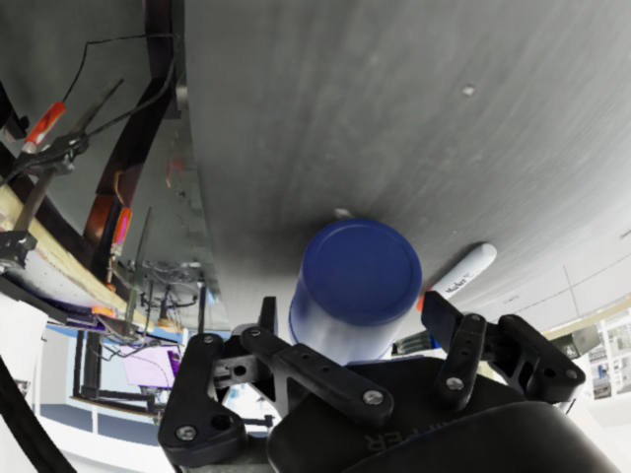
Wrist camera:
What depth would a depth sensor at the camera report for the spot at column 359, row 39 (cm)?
About 6.3 centimeters
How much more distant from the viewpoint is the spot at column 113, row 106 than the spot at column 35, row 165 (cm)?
About 61.5 centimeters
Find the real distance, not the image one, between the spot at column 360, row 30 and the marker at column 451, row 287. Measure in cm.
About 21.3 centimeters
